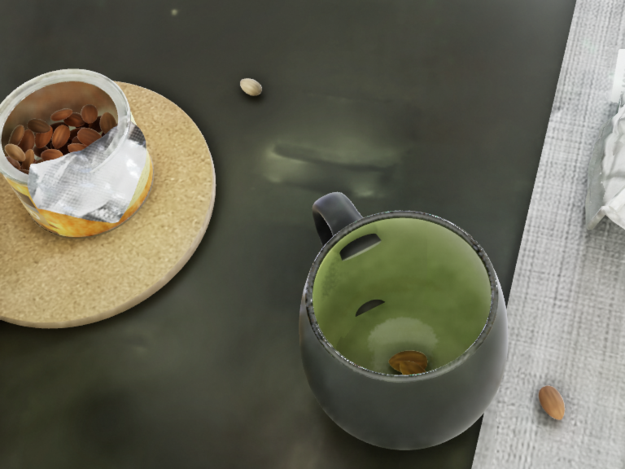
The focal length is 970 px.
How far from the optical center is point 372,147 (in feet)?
2.033

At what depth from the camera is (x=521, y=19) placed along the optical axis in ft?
2.167

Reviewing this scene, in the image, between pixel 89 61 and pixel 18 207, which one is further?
pixel 89 61

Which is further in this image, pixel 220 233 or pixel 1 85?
pixel 1 85

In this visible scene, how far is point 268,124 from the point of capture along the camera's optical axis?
25.08 inches

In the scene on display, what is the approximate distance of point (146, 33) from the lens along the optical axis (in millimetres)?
688

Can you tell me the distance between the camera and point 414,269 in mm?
527

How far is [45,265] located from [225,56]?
193 mm

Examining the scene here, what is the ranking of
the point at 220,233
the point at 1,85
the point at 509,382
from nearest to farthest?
the point at 509,382
the point at 220,233
the point at 1,85

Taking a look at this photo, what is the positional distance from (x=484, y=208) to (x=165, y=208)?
0.645ft

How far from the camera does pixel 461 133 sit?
24.34 inches

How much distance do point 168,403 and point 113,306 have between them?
68mm

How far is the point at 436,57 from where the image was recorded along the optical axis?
651mm

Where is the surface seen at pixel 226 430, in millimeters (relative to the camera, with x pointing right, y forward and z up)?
(-47, 535, -108)

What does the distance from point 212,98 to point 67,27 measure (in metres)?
0.133

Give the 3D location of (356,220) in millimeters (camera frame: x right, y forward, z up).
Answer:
(22, 489, 7)

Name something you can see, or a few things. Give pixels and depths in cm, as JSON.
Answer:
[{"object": "dark cup", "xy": [347, 350], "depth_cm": 53.7}, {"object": "tin", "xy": [99, 160], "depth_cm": 55.2}, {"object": "spilt almond", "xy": [556, 408], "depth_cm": 51.3}]

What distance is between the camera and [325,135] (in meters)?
0.628
